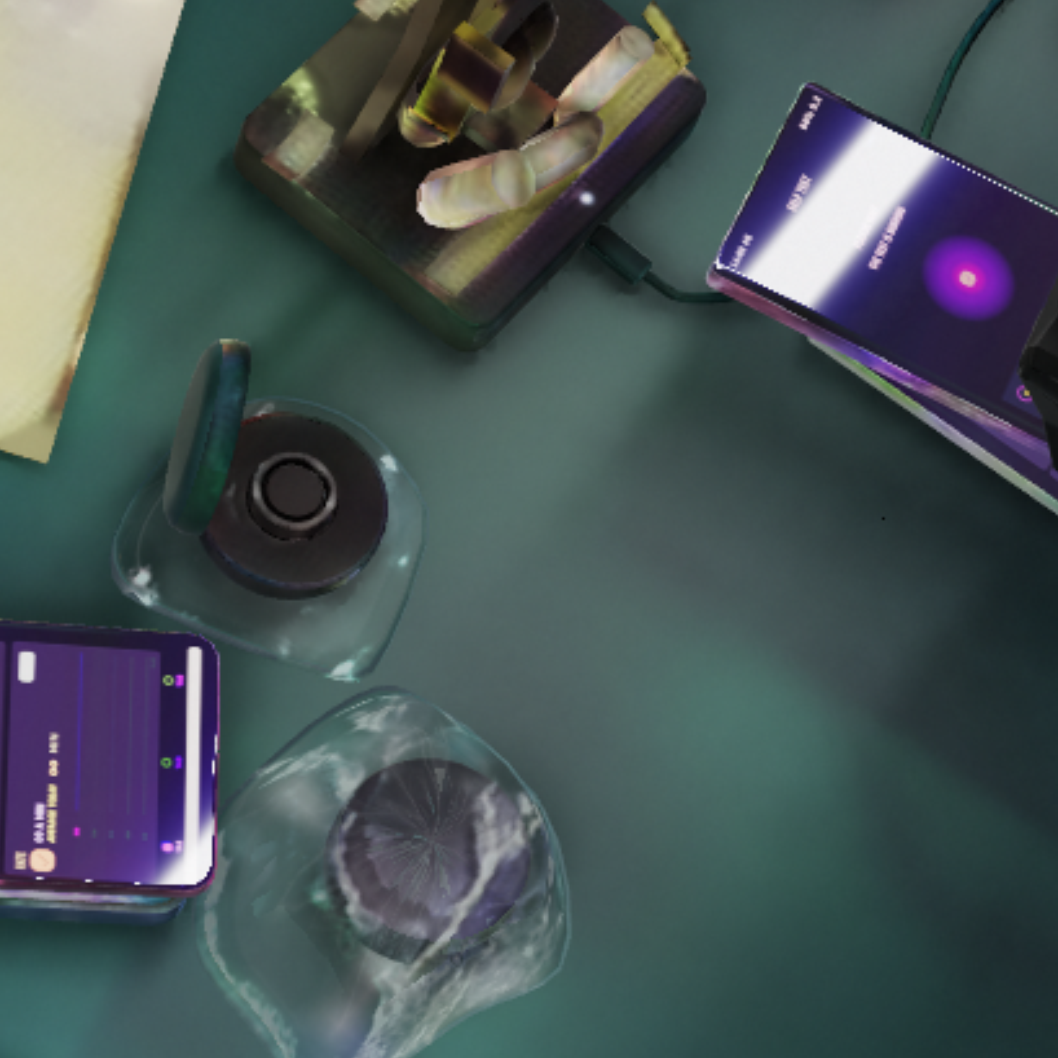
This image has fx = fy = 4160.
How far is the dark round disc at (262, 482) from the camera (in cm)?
119.6
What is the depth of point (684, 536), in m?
1.215
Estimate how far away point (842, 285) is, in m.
1.172
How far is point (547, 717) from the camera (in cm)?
117.9
